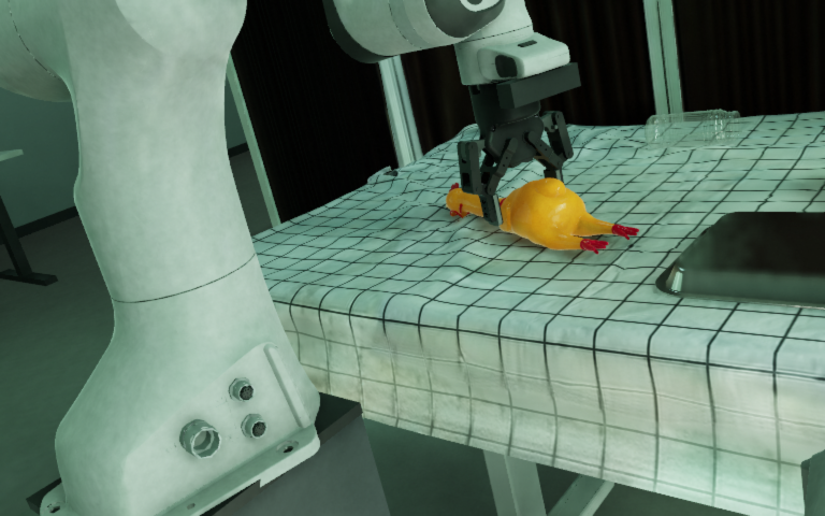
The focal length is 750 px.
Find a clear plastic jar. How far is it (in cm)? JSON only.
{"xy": [663, 134], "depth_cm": 110.3}
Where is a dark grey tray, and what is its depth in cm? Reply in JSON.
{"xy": [793, 262], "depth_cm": 63.0}
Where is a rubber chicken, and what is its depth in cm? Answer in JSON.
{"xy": [527, 215], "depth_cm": 84.5}
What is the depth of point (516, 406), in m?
0.720
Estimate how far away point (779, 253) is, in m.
0.654
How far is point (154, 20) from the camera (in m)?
0.420
